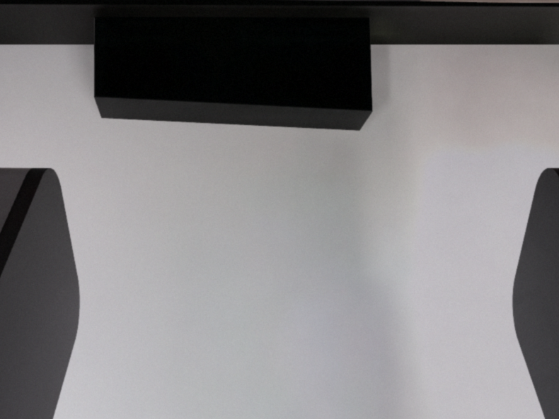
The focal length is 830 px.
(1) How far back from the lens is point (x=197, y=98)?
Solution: approximately 13.4 inches
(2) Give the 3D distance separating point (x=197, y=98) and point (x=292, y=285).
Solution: approximately 3.5 inches
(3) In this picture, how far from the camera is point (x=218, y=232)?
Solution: approximately 14.2 inches
